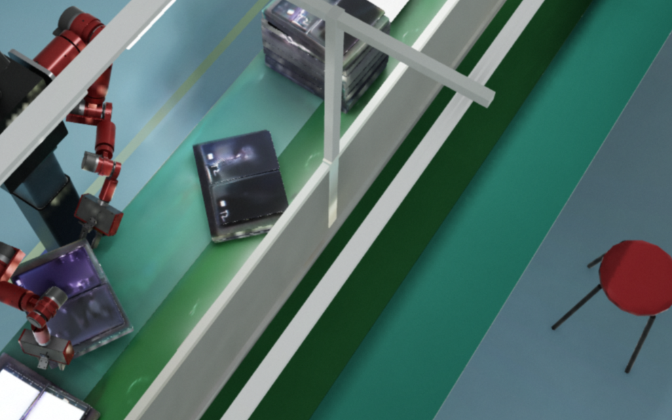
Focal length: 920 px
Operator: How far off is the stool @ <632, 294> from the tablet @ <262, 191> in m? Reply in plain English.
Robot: The direct distance between the tablet @ <262, 191> and the stool @ <632, 294> works out to 1.44 metres.
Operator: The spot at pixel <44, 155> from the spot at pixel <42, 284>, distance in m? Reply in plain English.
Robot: As the crow flies, the spot at pixel <44, 155> to the spot at pixel <42, 284> is 0.42 metres.
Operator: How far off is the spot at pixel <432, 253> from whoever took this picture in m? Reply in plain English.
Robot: From the viewpoint of this photo, the spot at pixel <432, 253> is 3.19 metres away.
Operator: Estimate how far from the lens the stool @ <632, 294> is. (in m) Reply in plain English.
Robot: From the look of it, the stool @ <632, 294> is 3.45 metres from the camera.
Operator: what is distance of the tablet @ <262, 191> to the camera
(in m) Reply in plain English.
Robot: The estimated depth of the tablet @ <262, 191> from the camera is 3.23 metres.
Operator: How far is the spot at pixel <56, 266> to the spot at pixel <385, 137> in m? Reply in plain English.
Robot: The distance from the spot at pixel <56, 266> to the spot at pixel <385, 137> is 1.20 metres.
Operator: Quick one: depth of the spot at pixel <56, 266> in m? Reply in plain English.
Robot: Looking through the camera, the spot at pixel <56, 266> is about 3.07 metres away.
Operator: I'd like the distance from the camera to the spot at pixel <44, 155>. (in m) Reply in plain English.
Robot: Looking through the camera, the spot at pixel <44, 155> is about 3.03 metres away.
